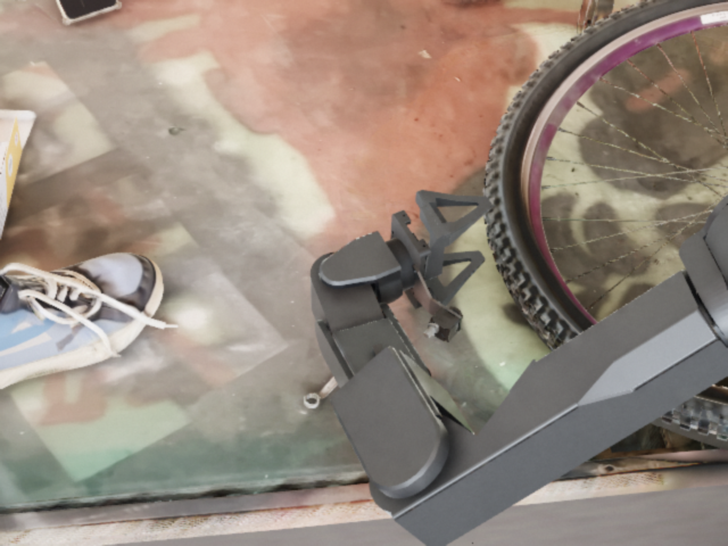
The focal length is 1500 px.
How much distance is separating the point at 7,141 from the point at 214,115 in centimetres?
27.4

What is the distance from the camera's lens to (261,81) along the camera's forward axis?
1966 mm

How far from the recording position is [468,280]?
1733 millimetres

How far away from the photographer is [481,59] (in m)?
2.016

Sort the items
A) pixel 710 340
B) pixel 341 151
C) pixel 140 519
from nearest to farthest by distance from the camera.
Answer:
pixel 710 340
pixel 140 519
pixel 341 151

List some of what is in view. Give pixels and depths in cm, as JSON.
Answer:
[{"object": "black tire", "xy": [510, 148], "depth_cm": 177.1}]

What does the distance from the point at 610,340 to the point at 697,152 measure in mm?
699

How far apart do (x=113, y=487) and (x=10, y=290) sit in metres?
0.229

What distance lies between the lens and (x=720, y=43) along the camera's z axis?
6.766ft

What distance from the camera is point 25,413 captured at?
1.574 meters

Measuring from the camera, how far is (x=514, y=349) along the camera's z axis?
1663mm

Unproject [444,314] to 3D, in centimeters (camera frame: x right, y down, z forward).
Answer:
(8.4, 4.3, 157.1)

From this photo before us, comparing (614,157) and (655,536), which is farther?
(614,157)

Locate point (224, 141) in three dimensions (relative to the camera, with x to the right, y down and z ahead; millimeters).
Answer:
(-174, -164, 1881)

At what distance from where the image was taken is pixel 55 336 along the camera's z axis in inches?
62.13

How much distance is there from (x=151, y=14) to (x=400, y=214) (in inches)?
24.98

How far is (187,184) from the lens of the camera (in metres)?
1.824

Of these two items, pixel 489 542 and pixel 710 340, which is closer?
pixel 710 340
